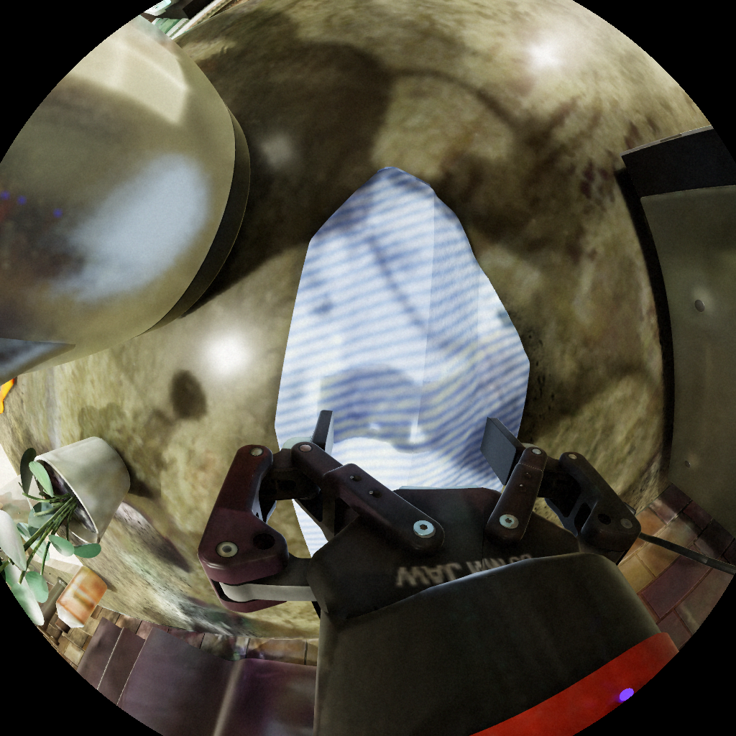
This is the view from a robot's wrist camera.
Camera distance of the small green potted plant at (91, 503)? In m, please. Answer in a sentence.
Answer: The camera sees the small green potted plant at (91, 503) at a depth of 0.121 m.
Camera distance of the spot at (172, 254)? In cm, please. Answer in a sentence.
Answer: Relative to the camera, the spot at (172, 254) sits at a depth of 8.2 cm.
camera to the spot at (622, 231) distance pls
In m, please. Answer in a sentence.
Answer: Seen from the camera, the spot at (622, 231) lies at a depth of 0.138 m.
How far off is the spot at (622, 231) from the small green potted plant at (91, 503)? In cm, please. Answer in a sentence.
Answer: The small green potted plant at (91, 503) and the spot at (622, 231) sit about 43.1 cm from each other.
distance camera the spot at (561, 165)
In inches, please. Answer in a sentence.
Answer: In camera coordinates, the spot at (561, 165) has a depth of 5.0 in.
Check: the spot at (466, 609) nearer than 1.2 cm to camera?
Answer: no
